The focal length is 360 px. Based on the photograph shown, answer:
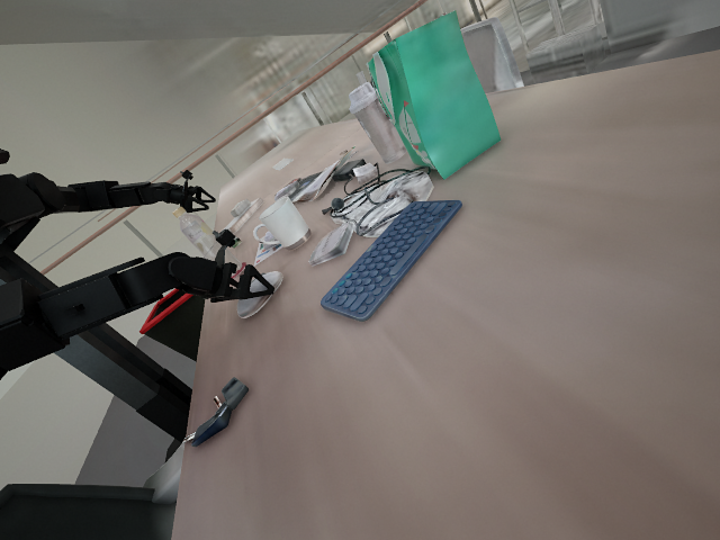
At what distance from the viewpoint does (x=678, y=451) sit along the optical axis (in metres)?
0.221

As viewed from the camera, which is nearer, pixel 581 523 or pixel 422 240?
pixel 581 523

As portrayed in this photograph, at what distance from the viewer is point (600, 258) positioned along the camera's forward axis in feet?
1.195

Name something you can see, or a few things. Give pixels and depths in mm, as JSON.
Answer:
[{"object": "blue computer keyboard", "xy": [406, 230], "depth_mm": 616}, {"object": "green tote bag", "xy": [441, 91], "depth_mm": 665}, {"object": "white cup", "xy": [279, 222], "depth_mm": 855}]

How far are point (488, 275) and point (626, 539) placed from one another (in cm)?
27.5

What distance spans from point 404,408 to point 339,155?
4.305 ft

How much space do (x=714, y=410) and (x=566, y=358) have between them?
3.66 inches

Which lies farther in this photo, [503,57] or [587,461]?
[503,57]

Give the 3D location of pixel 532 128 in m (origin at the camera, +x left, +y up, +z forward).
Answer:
(-0.325, 0.266, 0.679)

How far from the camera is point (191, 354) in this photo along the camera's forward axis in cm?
204.1

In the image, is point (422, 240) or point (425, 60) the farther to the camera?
point (425, 60)

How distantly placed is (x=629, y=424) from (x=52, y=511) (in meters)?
0.677

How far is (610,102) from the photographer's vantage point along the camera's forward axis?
592 millimetres

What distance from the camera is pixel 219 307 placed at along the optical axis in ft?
2.905

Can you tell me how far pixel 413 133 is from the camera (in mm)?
720

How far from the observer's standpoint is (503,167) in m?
0.628

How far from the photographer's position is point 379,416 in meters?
0.366

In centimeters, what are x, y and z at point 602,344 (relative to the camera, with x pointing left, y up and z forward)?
(-19.9, -6.1, 29.6)
